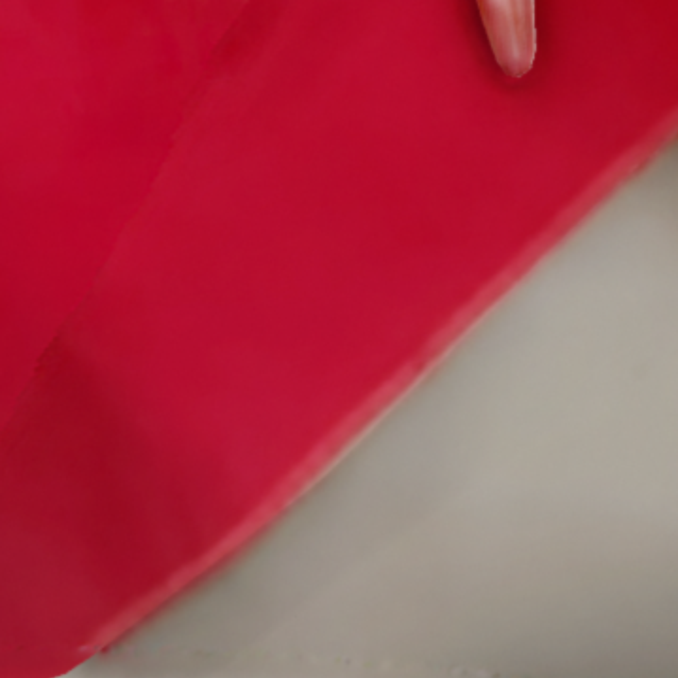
(1) Could you estimate how far the spot at pixel (x=322, y=178) is from the camera? Roughly is fine. Tell me briefly.
Solution: Approximately 7 in.
(2) The spot at pixel (x=101, y=669) is how far from the camera? Roughly is fine. Tell me briefly.
Solution: 7 in.
(3) Can you tell me which is farther away, the spot at pixel (x=112, y=563) or the spot at pixel (x=601, y=580)? Answer in a sentence.
Solution: The spot at pixel (x=601, y=580) is further.
(4) Camera distance of the spot at pixel (x=584, y=284)? Roughly is fine. Answer in a sentence.
Solution: That's 8 in.
(5) What's the depth of the spot at pixel (x=50, y=82) in this frame? Roughly is fine. Answer in a sentence.
Solution: The depth is 7 in.
(6) Find the distance between the spot at pixel (x=584, y=284) and the spot at pixel (x=322, y=178). Roughly is fine. Tell me briefly.
Solution: 2 in
